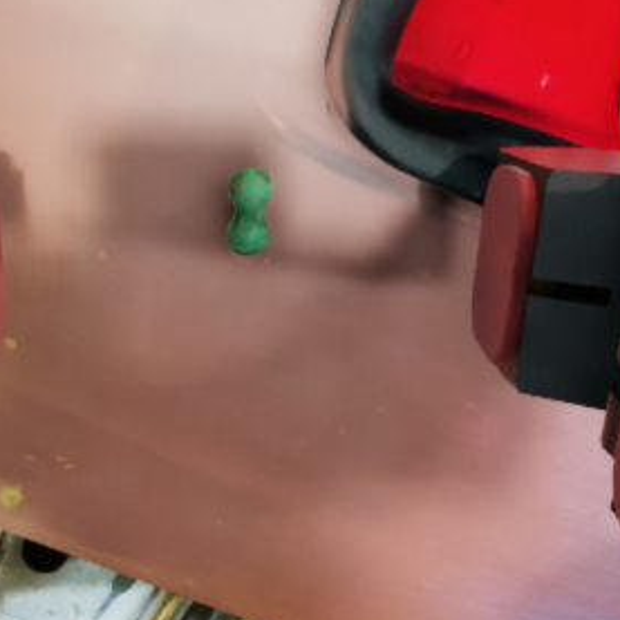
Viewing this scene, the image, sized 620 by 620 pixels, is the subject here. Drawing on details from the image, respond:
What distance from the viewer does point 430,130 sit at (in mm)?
185

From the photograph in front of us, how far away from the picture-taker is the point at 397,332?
0.675 ft

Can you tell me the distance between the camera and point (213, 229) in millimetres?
194

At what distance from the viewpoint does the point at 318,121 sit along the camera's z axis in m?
0.191

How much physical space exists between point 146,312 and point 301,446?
5.5 cm

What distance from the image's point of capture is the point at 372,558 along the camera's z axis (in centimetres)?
22.2

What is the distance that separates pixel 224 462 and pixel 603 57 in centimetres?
13.3

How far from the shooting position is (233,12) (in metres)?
0.183

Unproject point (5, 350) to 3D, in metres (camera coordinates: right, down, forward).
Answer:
(-0.078, 0.011, 0.195)

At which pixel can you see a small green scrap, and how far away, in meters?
(247, 231), 0.187 meters

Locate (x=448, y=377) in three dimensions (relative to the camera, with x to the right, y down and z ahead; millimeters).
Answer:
(36, 19, 211)

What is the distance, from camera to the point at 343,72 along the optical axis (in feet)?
0.596

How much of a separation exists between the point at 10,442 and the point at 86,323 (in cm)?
4.0

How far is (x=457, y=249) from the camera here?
202 millimetres

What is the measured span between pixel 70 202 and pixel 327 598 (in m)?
0.132
